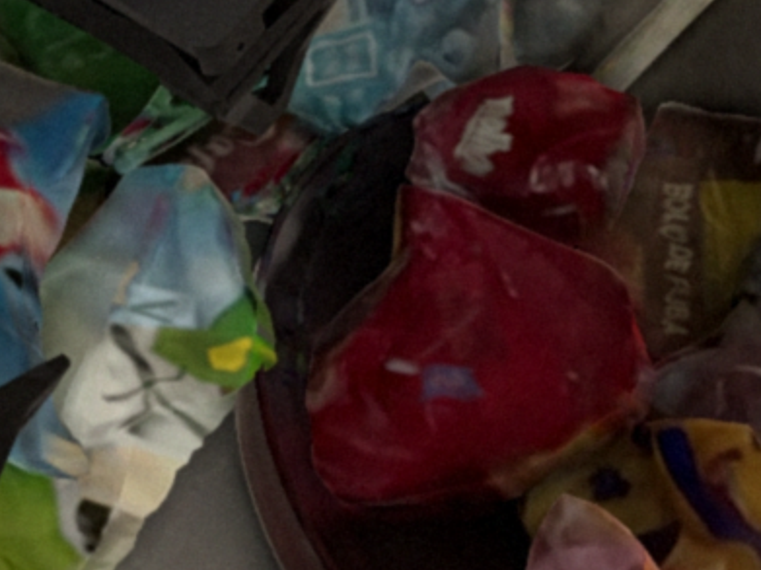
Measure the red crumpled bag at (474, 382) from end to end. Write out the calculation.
Actual span ~ 12.3 cm
Opposite edges: (332, 319), (601, 438)
Span in pixels = sqrt((601 - 332)**2 + (438 - 319)**2) = 294 px
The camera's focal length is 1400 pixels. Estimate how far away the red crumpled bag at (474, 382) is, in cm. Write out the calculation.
Depth = focal length * actual span / span in pixels = 1400 * 12.3 / 294 = 58.6 cm
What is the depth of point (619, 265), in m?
0.682
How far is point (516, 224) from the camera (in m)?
0.605
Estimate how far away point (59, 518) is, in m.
0.451
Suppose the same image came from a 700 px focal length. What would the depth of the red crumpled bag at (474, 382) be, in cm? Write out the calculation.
Depth = focal length * actual span / span in pixels = 700 * 12.3 / 294 = 29.3 cm
